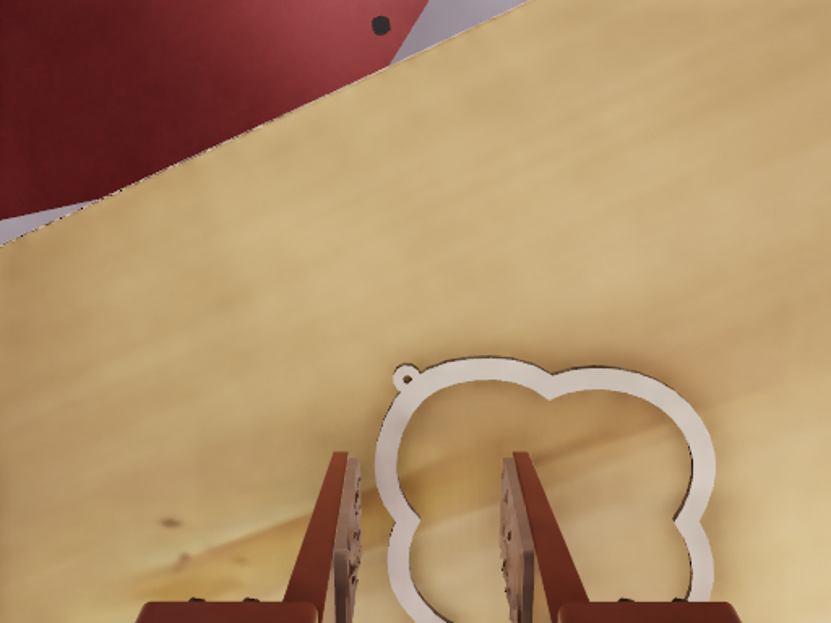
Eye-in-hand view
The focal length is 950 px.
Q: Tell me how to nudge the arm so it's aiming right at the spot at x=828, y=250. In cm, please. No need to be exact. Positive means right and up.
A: (9, 5)
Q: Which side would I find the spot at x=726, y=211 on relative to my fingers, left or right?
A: right
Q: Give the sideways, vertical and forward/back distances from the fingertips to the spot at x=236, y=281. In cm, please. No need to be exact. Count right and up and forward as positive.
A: (-4, 4, 2)
